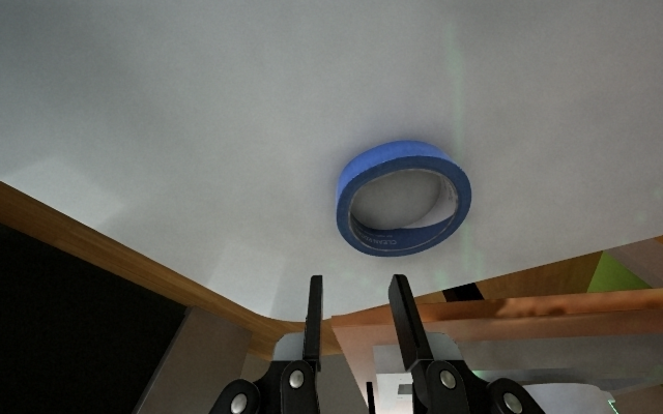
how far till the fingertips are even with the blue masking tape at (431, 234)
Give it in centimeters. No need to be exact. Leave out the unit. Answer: 5
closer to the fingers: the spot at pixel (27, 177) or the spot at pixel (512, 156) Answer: spot at pixel (512, 156)
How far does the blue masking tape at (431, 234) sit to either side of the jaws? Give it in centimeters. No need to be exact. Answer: 7 to the right
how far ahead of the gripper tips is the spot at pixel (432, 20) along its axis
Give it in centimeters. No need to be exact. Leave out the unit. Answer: 7
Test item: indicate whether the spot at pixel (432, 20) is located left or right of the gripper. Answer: right
